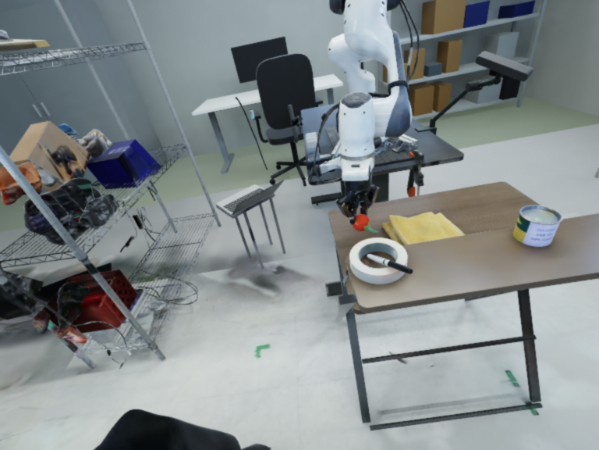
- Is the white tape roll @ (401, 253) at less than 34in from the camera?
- Yes
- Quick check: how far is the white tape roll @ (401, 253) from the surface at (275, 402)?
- About 38.8in
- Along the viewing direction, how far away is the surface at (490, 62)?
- About 37.4in
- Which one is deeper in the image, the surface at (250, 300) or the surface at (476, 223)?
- The surface at (250, 300)
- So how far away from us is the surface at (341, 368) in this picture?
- About 50.0in
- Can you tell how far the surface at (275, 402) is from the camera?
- About 47.3in
